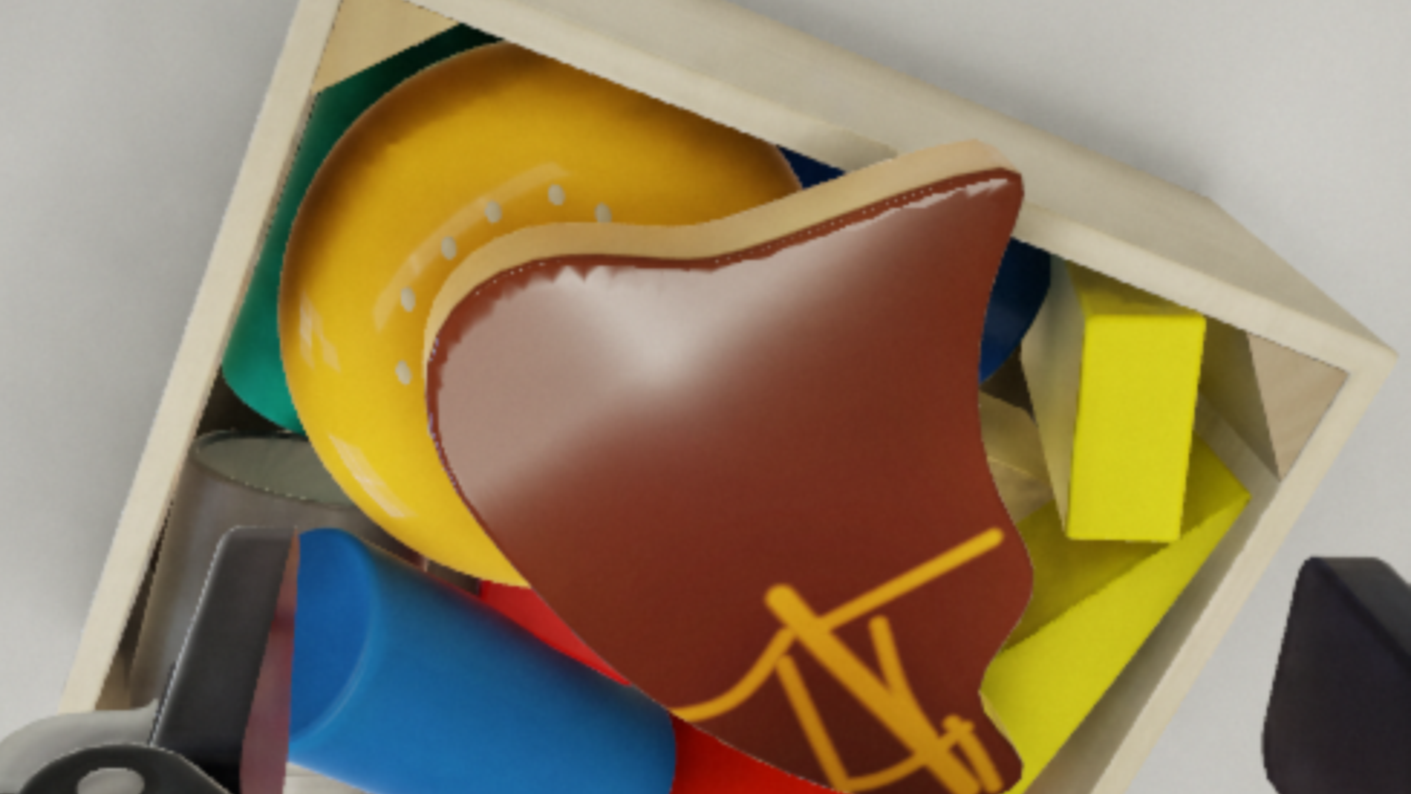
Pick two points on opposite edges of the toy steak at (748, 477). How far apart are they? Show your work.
True size ≈ 6.0 cm
Endpoints: (450, 485), (992, 472)
Size in the image = √((992 − 450)² + (485 − 472)²) = 542 px
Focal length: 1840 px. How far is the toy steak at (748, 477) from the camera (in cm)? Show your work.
Distance from the camera = focal length × true size ÷ size in the image = 1840 × 6.0 ÷ 542 = 20.4 cm
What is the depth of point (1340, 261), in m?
0.271
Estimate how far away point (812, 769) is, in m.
0.222
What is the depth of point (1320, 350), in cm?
21.0
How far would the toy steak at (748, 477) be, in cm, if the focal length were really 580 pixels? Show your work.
Distance from the camera = focal length × true size ÷ size in the image = 580 × 6.0 ÷ 542 = 6.4 cm
